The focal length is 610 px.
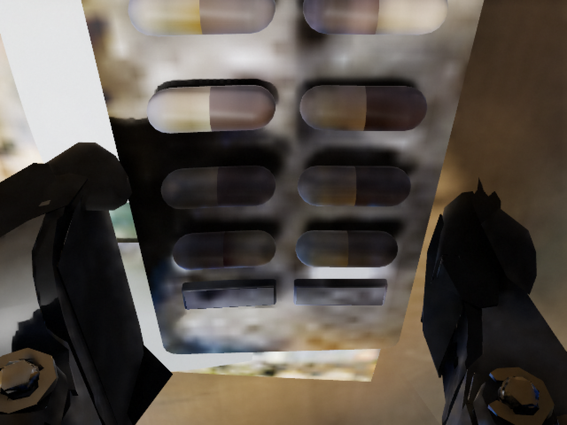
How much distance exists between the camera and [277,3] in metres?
0.090

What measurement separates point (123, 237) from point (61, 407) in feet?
0.602

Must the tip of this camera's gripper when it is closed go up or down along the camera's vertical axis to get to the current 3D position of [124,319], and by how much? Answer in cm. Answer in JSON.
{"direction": "down", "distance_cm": 1.9}

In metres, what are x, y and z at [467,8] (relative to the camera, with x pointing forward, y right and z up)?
(0.091, 0.028, 0.031)

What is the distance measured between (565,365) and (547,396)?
0.016 m

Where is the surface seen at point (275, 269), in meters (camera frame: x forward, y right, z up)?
(0.134, -0.002, -0.013)

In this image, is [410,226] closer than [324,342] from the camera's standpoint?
Yes

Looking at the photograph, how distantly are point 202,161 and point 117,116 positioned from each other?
0.017m

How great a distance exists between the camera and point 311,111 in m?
0.097

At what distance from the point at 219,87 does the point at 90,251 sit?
3.3 cm

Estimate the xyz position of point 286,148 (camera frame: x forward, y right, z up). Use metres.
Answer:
(0.110, 0.001, 0.012)

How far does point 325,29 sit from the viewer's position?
87 millimetres

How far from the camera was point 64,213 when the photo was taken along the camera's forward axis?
0.088m

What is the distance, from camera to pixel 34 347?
3.22 inches

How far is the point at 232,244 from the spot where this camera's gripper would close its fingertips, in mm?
15

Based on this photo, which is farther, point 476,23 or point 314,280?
point 314,280

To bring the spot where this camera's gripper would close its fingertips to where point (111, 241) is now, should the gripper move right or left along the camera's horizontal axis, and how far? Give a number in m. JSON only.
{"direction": "left", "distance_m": 0.030}

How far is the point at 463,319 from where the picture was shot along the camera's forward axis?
10.3 cm

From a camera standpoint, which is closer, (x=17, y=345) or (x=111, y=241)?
(x=17, y=345)

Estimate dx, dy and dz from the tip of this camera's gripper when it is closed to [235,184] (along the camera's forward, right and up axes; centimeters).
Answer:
(-2.1, -0.8, 0.5)

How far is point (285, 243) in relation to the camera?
0.128 metres

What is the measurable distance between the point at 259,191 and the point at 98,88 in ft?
0.373

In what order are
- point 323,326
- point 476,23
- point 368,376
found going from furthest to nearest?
1. point 368,376
2. point 323,326
3. point 476,23

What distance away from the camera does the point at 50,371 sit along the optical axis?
0.075m

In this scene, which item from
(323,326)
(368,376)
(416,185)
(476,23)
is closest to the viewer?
(476,23)

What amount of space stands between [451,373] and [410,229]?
0.030 meters

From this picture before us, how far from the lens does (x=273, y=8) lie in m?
0.087
